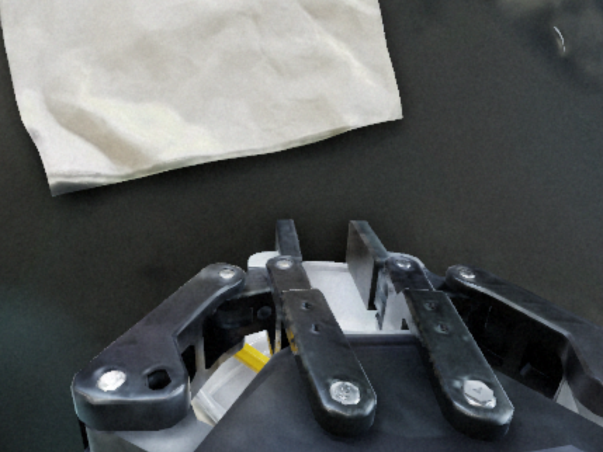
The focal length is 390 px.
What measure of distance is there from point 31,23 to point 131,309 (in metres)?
0.132

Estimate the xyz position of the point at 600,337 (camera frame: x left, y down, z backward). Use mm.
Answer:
(-73, 27, -103)

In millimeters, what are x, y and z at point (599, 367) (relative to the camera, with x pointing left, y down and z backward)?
(-66, 31, -93)

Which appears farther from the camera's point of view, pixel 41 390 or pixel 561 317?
pixel 41 390

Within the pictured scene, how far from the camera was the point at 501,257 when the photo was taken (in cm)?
19.1

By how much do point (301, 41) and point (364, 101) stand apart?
39 millimetres

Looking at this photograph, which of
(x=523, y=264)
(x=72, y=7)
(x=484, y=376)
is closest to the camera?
(x=484, y=376)

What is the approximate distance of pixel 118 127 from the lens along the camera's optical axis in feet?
0.526

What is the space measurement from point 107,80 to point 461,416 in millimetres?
175

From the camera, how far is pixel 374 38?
0.180m

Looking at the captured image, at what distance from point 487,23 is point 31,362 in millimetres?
259

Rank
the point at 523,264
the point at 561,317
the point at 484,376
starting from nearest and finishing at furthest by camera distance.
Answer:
the point at 484,376
the point at 561,317
the point at 523,264

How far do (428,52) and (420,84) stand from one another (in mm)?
16

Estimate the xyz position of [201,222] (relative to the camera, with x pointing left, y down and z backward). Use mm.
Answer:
(45, -2, -171)

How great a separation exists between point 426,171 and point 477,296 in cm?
7.9

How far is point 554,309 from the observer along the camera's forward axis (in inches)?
4.46

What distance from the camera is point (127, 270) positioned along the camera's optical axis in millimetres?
166

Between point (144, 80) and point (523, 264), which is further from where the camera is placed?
point (523, 264)

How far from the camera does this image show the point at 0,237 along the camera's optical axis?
15.9 cm

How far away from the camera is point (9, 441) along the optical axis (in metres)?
0.158

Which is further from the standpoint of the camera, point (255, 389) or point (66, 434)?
point (66, 434)

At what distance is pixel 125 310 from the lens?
0.545 ft

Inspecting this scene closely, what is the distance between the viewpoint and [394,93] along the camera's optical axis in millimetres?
180
